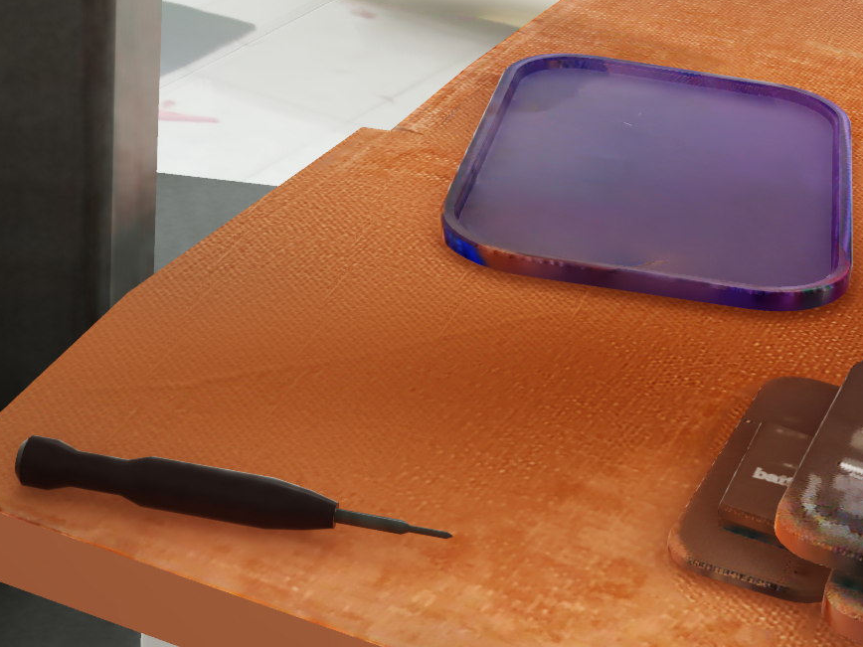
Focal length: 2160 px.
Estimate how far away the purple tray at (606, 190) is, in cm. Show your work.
True span ≈ 14.3 cm
Edge pixels: (465, 151), (851, 208)
Apparent span = √((851 - 465)² + (208 - 151)²) = 390 px
Distance = focal length · true span / apparent span = 2160 · 14.3 / 390 = 79.2 cm
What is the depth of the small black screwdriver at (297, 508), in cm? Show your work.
True span ≈ 11.8 cm
Edge pixels: (16, 458), (453, 536)
Apparent span = √((453 - 16)² + (536 - 458)²) = 444 px
Distance = focal length · true span / apparent span = 2160 · 11.8 / 444 = 57.4 cm
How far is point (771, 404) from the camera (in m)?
0.66
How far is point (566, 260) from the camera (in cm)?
72.5
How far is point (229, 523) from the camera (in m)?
0.57
